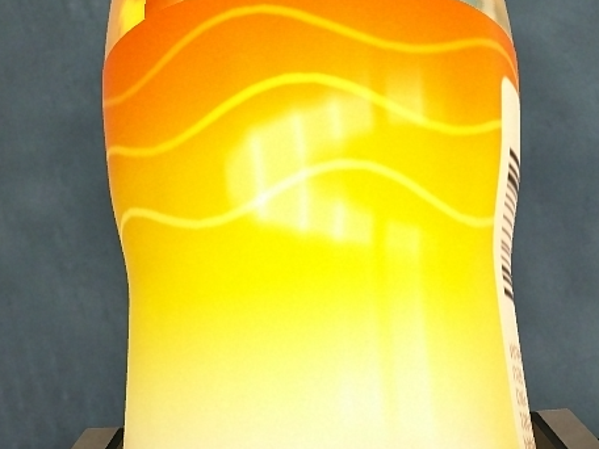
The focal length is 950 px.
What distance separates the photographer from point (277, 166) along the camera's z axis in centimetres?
12.0

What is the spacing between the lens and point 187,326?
0.121m

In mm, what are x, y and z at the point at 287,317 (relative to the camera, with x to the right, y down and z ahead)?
(-2, 11, 115)

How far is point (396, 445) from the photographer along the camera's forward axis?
110 mm

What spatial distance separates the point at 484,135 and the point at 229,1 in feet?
0.127

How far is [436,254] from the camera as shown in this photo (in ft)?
0.398

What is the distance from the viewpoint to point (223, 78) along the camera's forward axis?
0.404ft

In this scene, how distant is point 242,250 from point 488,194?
3.5cm

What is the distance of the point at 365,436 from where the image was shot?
11.0 centimetres

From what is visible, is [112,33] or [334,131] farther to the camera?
[112,33]

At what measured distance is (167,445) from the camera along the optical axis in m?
0.118

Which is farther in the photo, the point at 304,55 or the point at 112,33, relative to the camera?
the point at 112,33

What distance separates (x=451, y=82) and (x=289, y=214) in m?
0.029

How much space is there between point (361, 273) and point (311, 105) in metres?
0.022

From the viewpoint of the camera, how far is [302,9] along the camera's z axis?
0.403 feet

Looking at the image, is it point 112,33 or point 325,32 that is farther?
point 112,33

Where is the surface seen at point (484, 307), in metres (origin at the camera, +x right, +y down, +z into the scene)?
(0.024, 0.011, 0.124)

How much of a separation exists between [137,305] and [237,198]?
0.077ft

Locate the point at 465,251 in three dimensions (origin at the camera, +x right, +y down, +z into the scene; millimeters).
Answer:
(22, 4, 125)

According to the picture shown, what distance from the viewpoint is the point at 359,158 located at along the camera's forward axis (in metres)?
0.120

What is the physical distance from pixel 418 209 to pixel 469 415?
27 millimetres
